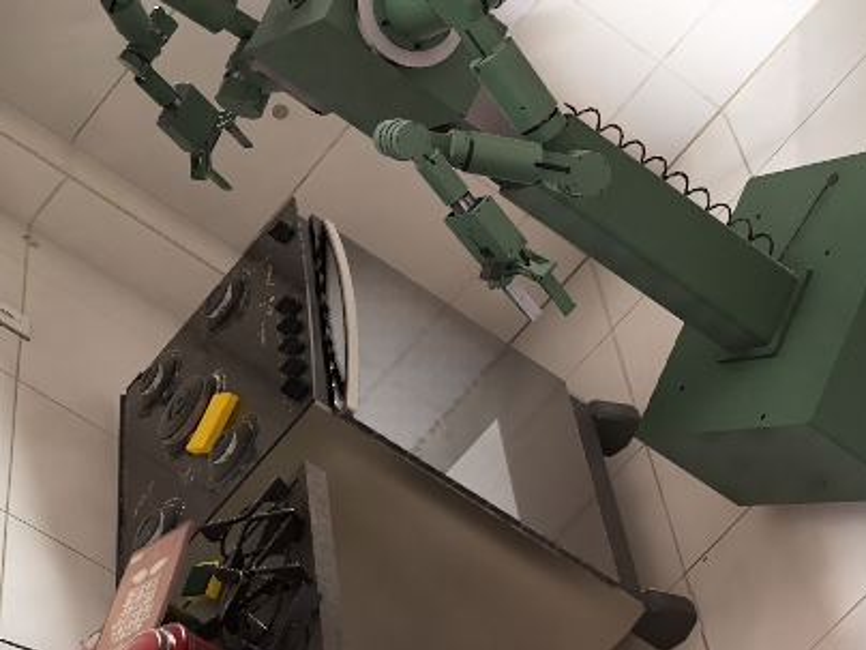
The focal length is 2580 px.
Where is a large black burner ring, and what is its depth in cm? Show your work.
Location: (196, 389)
Edge pixels: (161, 439), (199, 376)
Size in pixels = sqrt((199 - 161)^2 + (439 - 376)^2) = 74 px
Actual size ≈ 14.1 cm
Distance from the camera = focal length * actual size / size in pixels = 2580 * 14.1 / 74 = 491.6 cm
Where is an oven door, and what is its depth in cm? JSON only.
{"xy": [451, 372], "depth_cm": 501.7}
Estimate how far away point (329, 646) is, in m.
3.884
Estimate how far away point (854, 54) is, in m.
5.549
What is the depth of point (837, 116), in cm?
546.5
